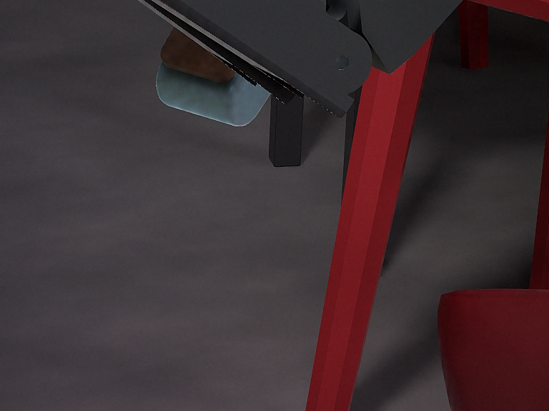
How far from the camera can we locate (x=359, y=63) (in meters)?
0.37

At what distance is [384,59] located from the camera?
368 millimetres

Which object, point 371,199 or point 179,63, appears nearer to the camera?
point 179,63

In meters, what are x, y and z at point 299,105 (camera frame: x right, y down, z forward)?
(0.027, -0.107, 2.314)

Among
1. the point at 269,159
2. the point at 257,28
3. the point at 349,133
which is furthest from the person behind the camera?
the point at 269,159

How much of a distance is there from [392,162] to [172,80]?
1.22m

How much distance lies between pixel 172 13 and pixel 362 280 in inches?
53.03

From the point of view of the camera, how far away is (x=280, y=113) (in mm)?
2313

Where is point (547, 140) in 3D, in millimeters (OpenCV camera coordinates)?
(243, -58, 1924)

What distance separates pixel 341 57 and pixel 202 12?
0.03 meters

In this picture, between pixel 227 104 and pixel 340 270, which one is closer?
pixel 227 104

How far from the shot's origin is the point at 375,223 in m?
1.70

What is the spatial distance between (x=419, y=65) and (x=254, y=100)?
1.20 metres

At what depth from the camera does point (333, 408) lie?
5.765ft

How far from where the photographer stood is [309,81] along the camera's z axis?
36.3cm

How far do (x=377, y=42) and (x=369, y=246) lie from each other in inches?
52.64

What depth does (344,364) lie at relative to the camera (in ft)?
5.72

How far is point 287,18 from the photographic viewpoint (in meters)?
0.36

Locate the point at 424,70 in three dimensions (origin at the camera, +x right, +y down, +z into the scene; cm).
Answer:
(11.4, -10.3, 165.5)

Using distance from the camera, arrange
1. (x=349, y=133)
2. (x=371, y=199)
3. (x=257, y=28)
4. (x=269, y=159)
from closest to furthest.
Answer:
(x=257, y=28), (x=371, y=199), (x=349, y=133), (x=269, y=159)

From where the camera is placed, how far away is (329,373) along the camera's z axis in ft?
5.73

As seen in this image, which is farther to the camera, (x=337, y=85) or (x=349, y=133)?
(x=349, y=133)
